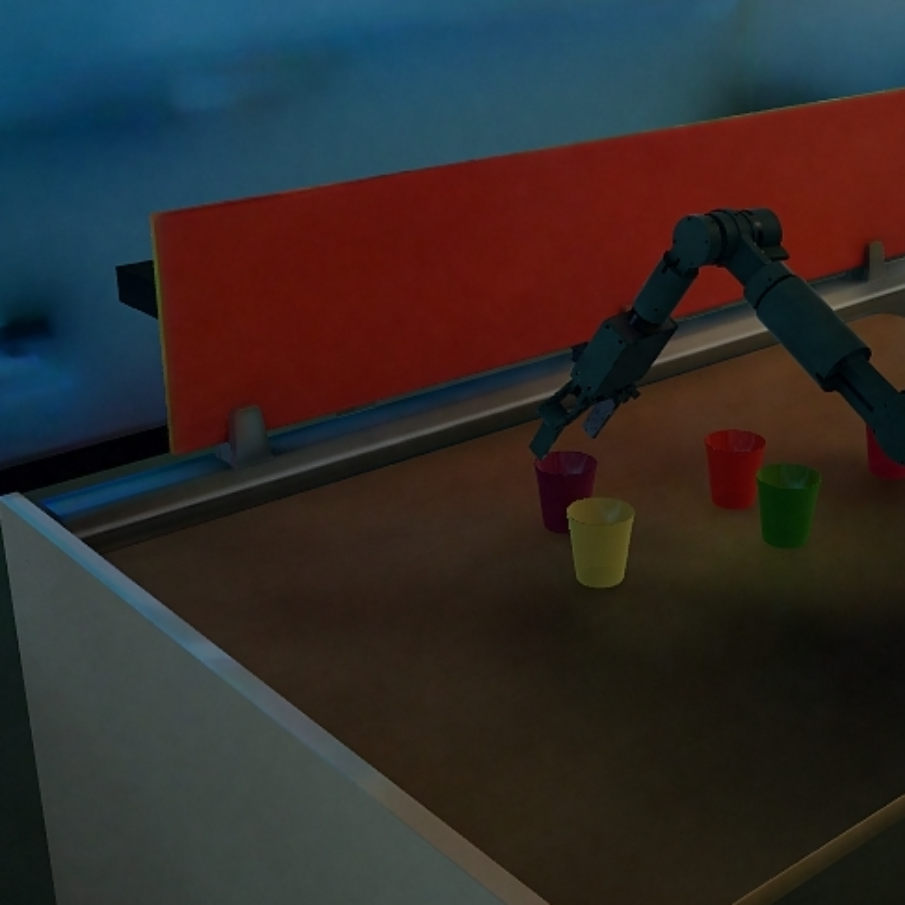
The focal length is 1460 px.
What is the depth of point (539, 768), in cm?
132.3
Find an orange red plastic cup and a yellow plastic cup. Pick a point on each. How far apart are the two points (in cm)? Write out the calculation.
Orange red plastic cup: at (727, 487), depth ≈ 183.2 cm
Yellow plastic cup: at (608, 552), depth ≈ 162.8 cm
Offset across the image ≈ 16.9 cm
Depth offset = 183.2 - 162.8 = 20.4 cm
Distance = √(offset across the image² + depth offset²) = √(16.9² + 20.4²) = 26.5 cm
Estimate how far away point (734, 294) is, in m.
2.454
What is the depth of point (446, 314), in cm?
205.5
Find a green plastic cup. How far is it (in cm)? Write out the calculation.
Location: (788, 495)
Edge pixels: (788, 462), (788, 547)
Size in the image = 547 - 462 = 85 px
Actual size ≈ 10.6 cm
Depth = focal length · actual size / size in the image = 1460 · 10.6 / 85 = 182.1 cm
